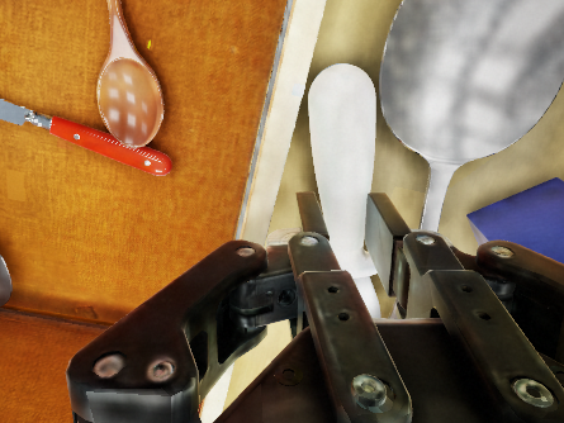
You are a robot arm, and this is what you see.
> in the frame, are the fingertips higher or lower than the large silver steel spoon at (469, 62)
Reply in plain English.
In the frame, the fingertips appear lower than the large silver steel spoon at (469, 62).
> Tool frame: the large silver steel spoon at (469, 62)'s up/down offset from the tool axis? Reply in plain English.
Moving 5.9 centimetres up aligns it.
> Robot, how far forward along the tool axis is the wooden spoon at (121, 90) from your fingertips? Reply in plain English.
About 13.0 centimetres along the axis.
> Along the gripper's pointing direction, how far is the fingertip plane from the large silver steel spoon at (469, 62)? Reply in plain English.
That'd be 0.6 centimetres.
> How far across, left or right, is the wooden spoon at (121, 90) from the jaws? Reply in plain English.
12.3 centimetres left, more or less.
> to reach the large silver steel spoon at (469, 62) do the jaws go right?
Yes.
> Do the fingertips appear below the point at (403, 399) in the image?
No.
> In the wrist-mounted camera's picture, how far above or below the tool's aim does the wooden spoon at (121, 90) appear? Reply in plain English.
You need 3.0 centimetres up.
